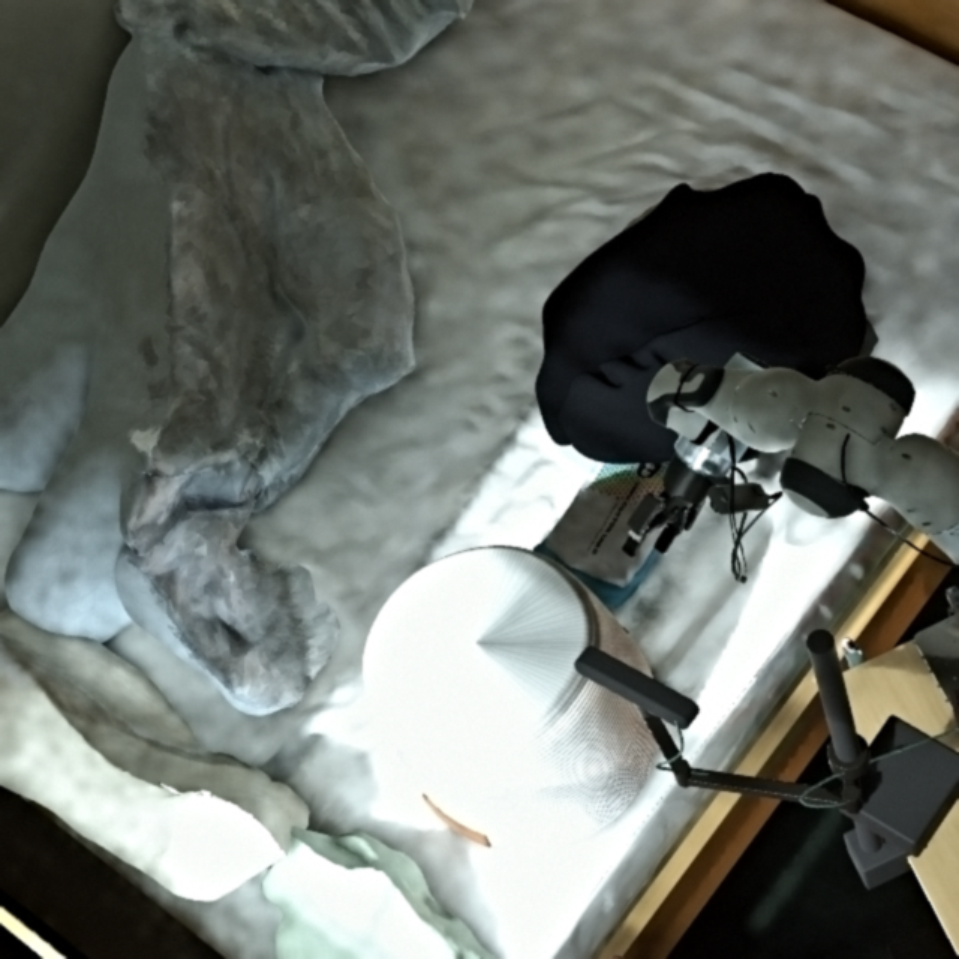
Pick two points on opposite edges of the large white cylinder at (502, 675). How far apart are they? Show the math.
True span ~ 48.5 cm
Opposite edges: (434, 561), (595, 831)
Apparent span = sqrt((595 - 434)**2 + (831 - 561)**2) = 314 px
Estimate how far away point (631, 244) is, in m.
4.257
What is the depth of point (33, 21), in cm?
431.2
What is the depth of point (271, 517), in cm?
431.4
